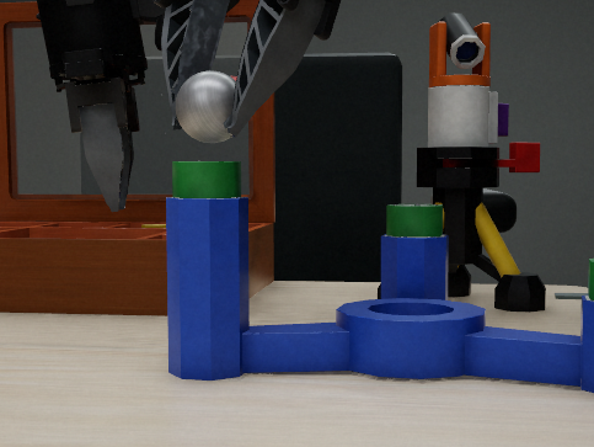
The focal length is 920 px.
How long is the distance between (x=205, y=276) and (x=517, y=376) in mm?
149

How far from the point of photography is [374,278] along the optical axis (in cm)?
120.5

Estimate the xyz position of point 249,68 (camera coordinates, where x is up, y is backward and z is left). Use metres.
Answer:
(0.070, -0.417, 0.022)

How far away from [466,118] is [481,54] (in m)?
0.045

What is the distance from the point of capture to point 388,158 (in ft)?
3.915

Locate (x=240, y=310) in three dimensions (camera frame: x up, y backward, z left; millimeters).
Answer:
(-41, -429, 27)

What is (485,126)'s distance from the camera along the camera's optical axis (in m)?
0.641

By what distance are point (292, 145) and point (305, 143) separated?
18 millimetres

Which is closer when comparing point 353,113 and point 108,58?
point 108,58

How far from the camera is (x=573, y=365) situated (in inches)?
15.95

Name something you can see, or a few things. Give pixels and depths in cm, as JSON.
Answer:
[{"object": "silver ball", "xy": [207, 106], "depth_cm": 41.9}, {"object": "stand", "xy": [439, 168], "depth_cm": 63.3}, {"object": "forked cylinder", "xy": [465, 113], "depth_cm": 63.3}]

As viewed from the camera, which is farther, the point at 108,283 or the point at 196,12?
the point at 108,283

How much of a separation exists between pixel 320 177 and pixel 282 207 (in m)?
0.064

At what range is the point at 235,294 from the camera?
1.398ft

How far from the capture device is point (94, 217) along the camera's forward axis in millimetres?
812

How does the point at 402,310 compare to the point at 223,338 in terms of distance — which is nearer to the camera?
the point at 223,338

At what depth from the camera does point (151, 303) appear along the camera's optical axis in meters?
0.608

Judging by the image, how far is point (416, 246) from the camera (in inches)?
19.56
